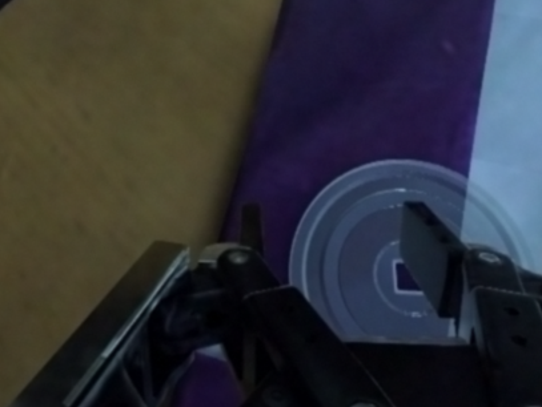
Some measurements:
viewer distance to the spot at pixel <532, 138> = 0.211 metres
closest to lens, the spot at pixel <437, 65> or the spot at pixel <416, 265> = the spot at pixel <416, 265>
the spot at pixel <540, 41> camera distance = 0.213 metres
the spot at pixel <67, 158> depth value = 0.219 metres
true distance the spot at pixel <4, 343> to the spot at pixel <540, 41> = 0.282 metres
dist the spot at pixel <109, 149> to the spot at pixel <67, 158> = 0.022 metres
